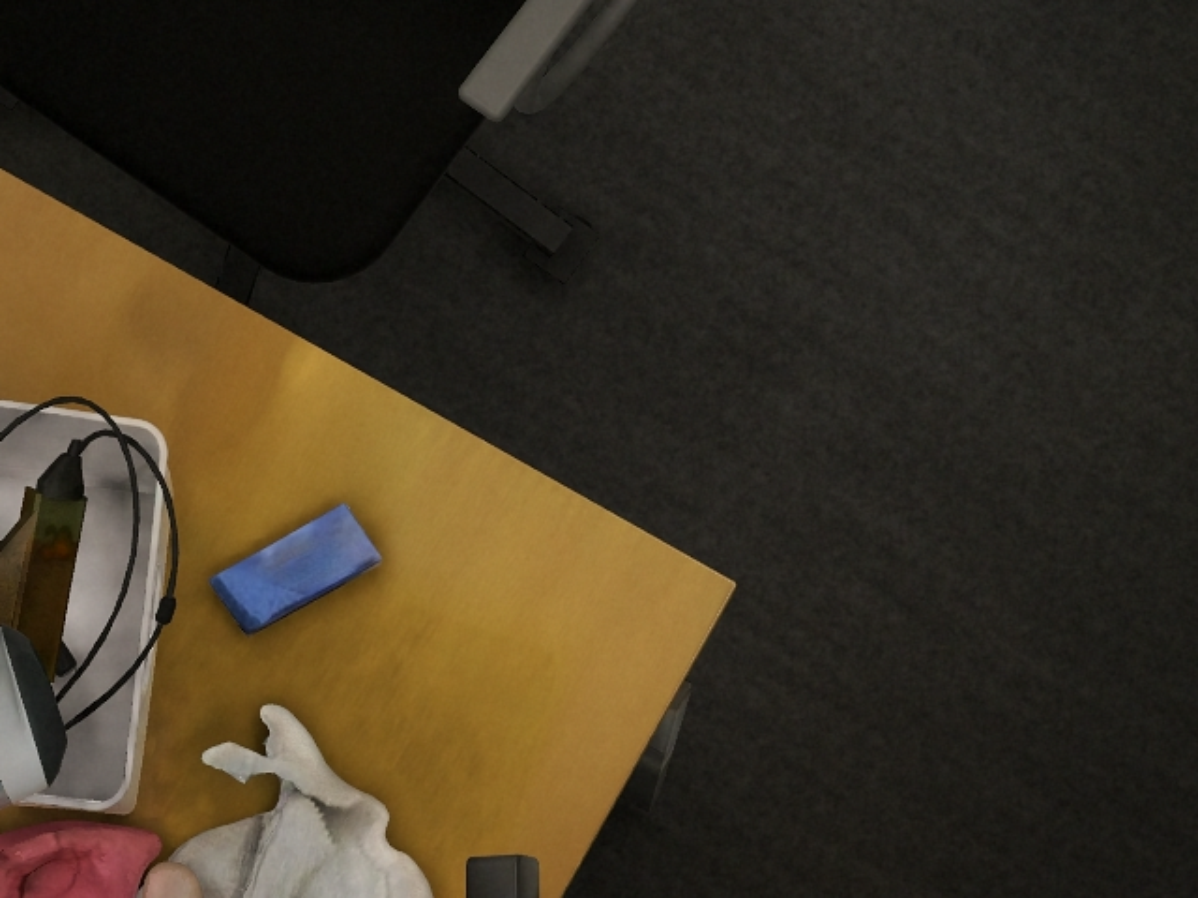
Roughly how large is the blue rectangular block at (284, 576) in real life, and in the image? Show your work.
Physical size ≈ 11.8 cm
Endpoints: (226, 609), (364, 532)
Apparent size = √((364 - 226)² + (609 - 532)²) = 158 px
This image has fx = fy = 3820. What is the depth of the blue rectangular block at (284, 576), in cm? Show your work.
Distance = focal length · physical size / apparent size = 3820 · 11.8 / 158 = 285.3 cm
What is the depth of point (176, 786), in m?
2.849
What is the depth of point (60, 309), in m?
2.916
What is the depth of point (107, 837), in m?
2.798
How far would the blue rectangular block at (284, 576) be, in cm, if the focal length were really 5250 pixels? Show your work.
Distance = focal length · physical size / apparent size = 5250 · 11.8 / 158 = 392.1 cm
